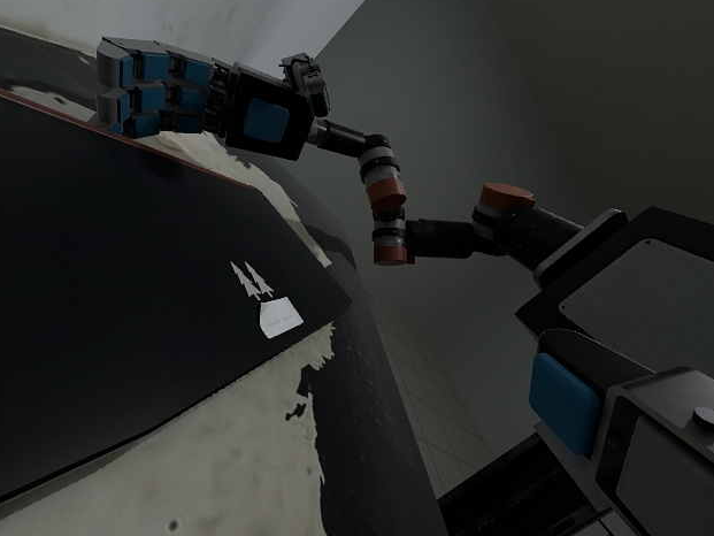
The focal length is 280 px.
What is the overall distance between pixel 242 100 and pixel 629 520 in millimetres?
449

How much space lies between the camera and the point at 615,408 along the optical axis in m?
0.07

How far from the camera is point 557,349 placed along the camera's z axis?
0.267 ft

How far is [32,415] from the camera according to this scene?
0.11m

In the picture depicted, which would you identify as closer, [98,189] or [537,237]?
[98,189]

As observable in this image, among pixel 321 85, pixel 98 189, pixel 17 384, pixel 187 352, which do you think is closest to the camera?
pixel 17 384

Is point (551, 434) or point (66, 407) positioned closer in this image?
point (66, 407)

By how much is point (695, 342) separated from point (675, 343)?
0.054 feet

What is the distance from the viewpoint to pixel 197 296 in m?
0.20

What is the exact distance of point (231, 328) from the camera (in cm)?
20.8

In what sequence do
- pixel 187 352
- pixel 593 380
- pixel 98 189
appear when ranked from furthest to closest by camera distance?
1. pixel 98 189
2. pixel 187 352
3. pixel 593 380

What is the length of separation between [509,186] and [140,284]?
82.5 cm

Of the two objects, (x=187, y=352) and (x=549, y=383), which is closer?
(x=549, y=383)

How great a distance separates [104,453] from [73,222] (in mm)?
134

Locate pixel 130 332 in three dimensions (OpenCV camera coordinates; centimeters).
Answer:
(-11.8, 3.1, 15.1)

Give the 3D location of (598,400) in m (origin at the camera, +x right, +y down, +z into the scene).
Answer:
(0.059, 0.031, 0.068)

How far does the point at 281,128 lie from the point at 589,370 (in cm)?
43.5

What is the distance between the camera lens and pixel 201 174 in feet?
1.14

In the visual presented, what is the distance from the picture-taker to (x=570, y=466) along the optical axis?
20.52 inches

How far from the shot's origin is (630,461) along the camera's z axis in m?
0.06

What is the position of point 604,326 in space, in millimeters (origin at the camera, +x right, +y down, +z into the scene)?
(361, 78, 400)

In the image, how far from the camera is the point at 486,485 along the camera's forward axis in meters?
0.65

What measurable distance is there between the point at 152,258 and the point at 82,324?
69mm
